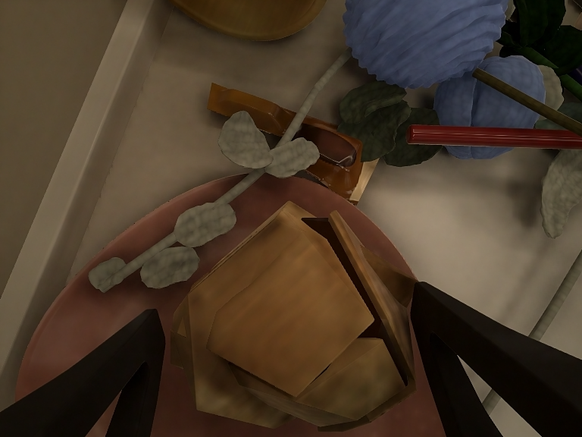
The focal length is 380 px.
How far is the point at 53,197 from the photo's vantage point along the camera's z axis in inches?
6.40

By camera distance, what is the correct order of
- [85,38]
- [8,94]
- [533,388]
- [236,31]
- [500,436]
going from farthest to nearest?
1. [236,31]
2. [85,38]
3. [8,94]
4. [500,436]
5. [533,388]

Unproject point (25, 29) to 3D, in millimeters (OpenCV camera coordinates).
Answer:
(-95, -67, 135)

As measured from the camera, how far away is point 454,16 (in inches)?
5.34

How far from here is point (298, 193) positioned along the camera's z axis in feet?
0.538

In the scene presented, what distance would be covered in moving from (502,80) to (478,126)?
0.76 inches

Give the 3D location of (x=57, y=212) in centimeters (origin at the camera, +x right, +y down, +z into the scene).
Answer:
(-9.9, -0.2, 16.1)

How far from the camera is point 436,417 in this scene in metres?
0.141

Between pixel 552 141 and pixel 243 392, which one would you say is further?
pixel 552 141

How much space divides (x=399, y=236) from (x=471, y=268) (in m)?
0.035

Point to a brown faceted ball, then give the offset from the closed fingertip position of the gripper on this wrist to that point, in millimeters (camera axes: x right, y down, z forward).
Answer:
[255,328], offset (-7, -3, -27)

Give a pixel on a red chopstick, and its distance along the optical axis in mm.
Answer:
[440, 133], 152 mm

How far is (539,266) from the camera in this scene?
17.5 cm

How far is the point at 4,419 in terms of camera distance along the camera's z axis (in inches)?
2.49

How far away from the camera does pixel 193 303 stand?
87mm

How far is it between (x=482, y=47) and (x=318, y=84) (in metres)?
0.066

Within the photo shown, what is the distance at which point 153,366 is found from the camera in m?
0.105

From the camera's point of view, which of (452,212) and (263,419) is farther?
(452,212)

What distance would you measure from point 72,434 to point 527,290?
18.0cm
